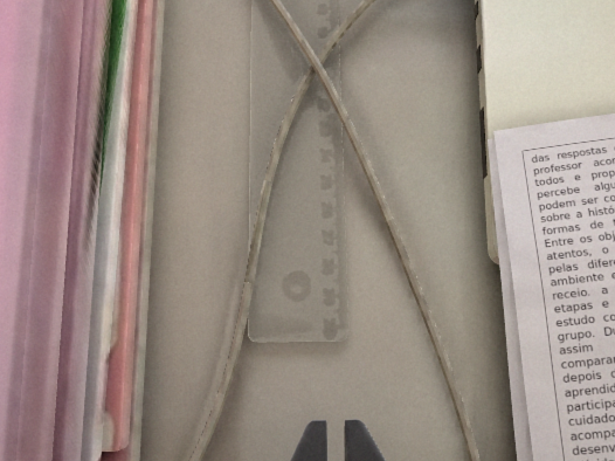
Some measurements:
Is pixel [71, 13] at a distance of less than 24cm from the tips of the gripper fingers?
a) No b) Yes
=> b
